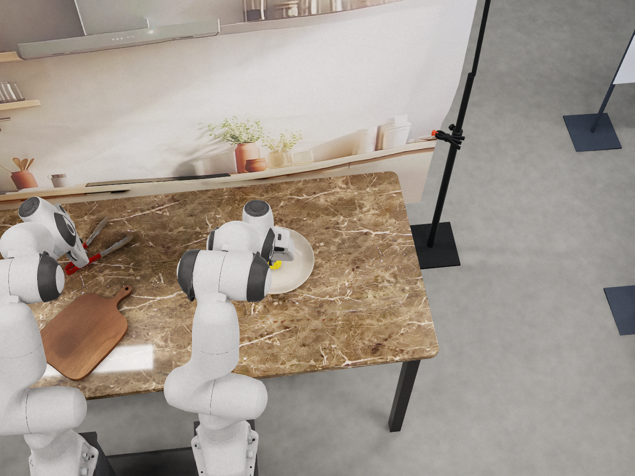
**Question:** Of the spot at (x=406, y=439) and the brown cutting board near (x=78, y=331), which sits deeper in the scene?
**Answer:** the spot at (x=406, y=439)

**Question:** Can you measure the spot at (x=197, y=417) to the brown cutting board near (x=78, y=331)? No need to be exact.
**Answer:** roughly 0.8 m

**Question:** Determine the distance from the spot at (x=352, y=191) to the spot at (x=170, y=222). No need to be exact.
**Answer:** roughly 0.6 m

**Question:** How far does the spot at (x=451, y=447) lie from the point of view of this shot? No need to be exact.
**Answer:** roughly 3.2 m

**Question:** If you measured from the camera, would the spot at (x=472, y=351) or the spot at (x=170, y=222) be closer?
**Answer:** the spot at (x=170, y=222)

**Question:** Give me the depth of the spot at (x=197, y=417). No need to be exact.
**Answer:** roughly 3.2 m

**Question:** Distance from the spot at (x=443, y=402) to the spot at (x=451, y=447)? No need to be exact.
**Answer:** roughly 0.2 m

